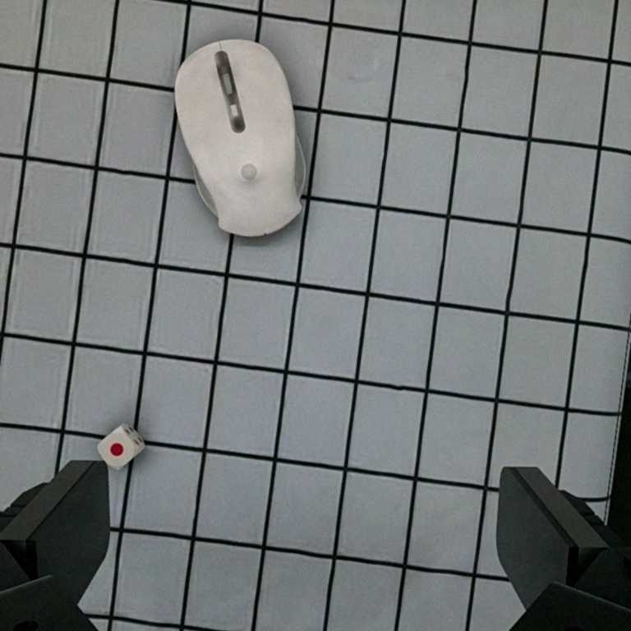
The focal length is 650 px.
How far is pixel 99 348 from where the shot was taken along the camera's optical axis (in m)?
0.345

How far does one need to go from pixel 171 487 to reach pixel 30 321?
0.379 feet

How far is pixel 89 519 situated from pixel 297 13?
302 mm

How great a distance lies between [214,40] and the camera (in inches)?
13.71

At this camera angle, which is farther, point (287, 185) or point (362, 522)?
point (362, 522)

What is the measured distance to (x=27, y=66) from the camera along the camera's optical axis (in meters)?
0.345

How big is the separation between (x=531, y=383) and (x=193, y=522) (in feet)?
0.643

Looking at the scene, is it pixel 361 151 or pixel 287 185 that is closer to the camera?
pixel 287 185

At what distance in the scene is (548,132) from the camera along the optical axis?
13.75 inches

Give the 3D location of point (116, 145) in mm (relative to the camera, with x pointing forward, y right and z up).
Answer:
(346, -106, 91)

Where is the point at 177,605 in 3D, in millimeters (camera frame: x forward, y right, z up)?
(346, -74, -154)

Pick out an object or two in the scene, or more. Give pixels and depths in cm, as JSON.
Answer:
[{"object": "white die", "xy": [112, 444], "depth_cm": 32.8}, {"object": "white mouse", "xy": [229, 80], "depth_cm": 31.7}]

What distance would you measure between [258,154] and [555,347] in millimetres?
187

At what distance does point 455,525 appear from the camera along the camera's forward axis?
1.144 ft

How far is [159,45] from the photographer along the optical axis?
0.347 meters

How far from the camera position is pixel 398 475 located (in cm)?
34.9

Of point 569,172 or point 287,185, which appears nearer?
point 287,185

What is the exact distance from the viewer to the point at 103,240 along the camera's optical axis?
0.345 meters
